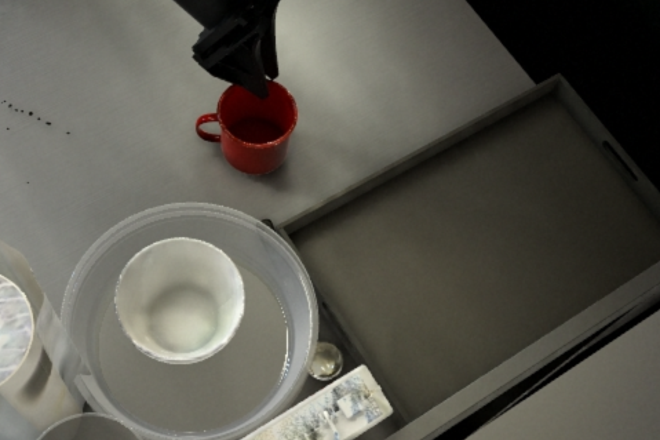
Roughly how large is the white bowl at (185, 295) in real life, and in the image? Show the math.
Physical size ≈ 13.1 cm
Edge pixels: (134, 346), (225, 254)
Size in pixels = sqrt((225 - 134)^2 + (346 - 254)^2) = 129 px
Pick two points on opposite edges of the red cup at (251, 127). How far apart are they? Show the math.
Physical size ≈ 10.7 cm
Edge pixels: (224, 155), (289, 91)
Size in pixels = sqrt((289 - 224)^2 + (155 - 91)^2) = 91 px
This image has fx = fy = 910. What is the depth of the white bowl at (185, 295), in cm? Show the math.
Distance from the camera = focal length * physical size / size in pixels = 910 * 13.1 / 129 = 92.4 cm
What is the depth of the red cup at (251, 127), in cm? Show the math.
Distance from the camera = focal length * physical size / size in pixels = 910 * 10.7 / 91 = 107.0 cm
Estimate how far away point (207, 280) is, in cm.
97.2
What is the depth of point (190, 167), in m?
1.077
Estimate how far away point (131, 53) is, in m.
1.134
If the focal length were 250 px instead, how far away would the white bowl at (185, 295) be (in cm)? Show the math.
Distance from the camera = focal length * physical size / size in pixels = 250 * 13.1 / 129 = 25.4 cm
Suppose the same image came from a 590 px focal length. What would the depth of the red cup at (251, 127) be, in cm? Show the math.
Distance from the camera = focal length * physical size / size in pixels = 590 * 10.7 / 91 = 69.4 cm
